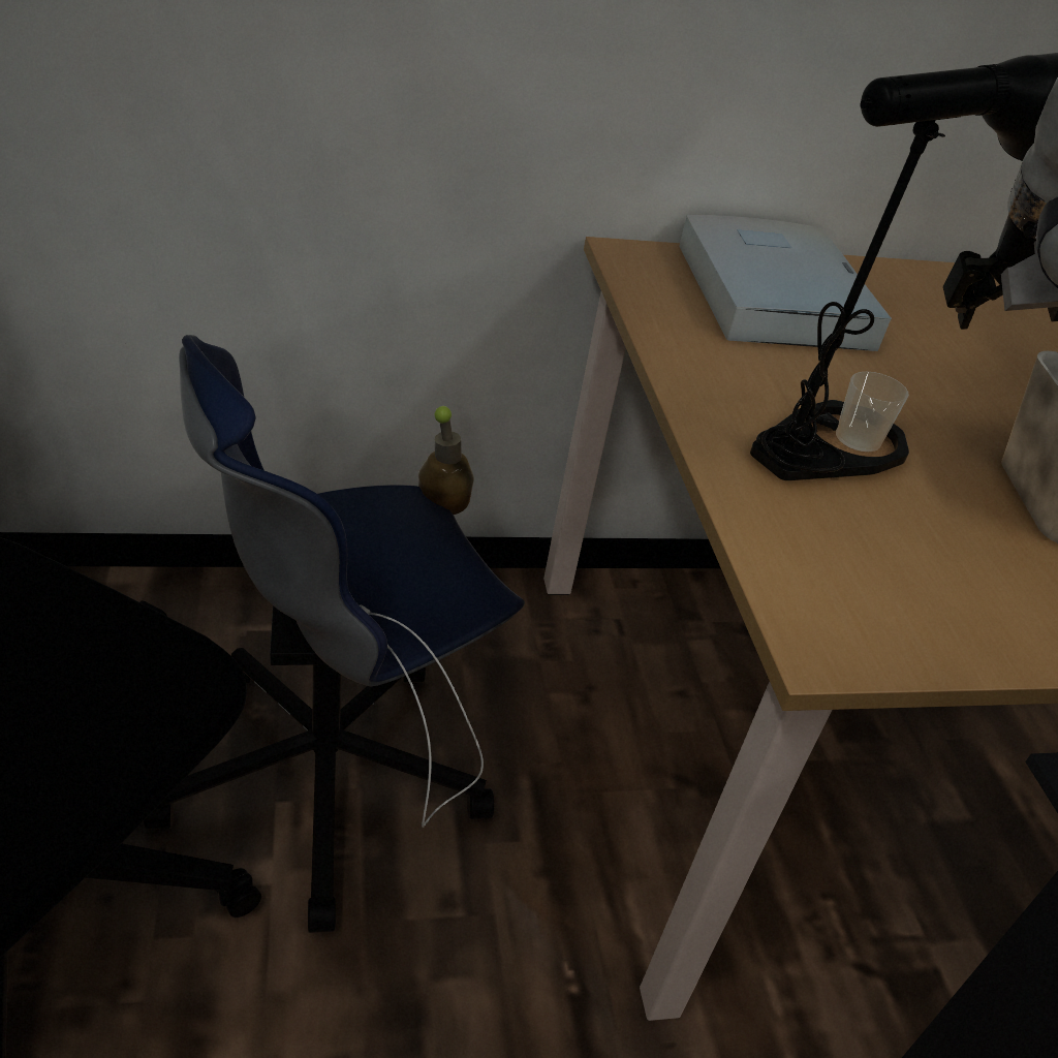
Operator: Order the office chair at <424, 580> and the black desk lamp at <1014, 106> by distance to the camera: which is closest?
a: the black desk lamp
b: the office chair
Robot: a
Operator: distance the translucent cup at <859, 412> and the cardboard box at <749, 288>
a: 0.33 meters
b: 0.87 meters
c: 0.54 meters
Robot: a
Operator: What's the camera depth reading for the cardboard box at <749, 288>?
a: 2.85 meters
b: 0.82 meters
c: 1.53 meters
d: 0.44 meters
Robot: c
